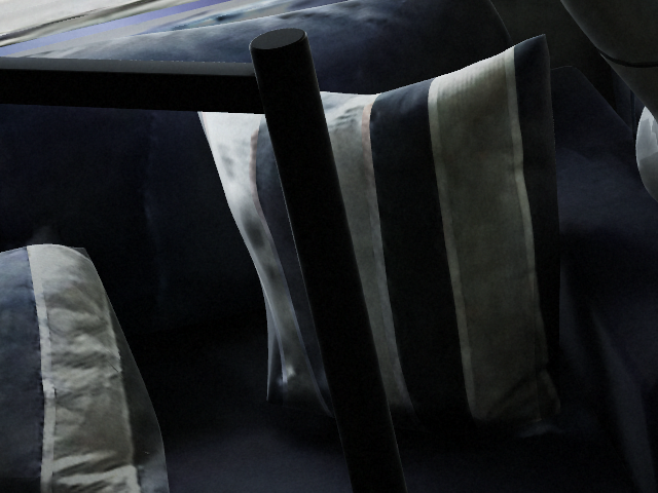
Operator: How far away does the spot at <526, 299> sit from the point where this was shot (metres)?
Robot: 2.27 m.
Operator: What's the distance from my viewpoint to the spot at <541, 237> (metres)?
Robot: 2.27 m.
Operator: So how far away from us is the spot at <442, 27> in this picture (metres)?
Robot: 2.56 m.
Operator: Determine the distance from the spot at <442, 27> to the spot at <131, 264>. (Unit: metres)
Robot: 0.49 m.
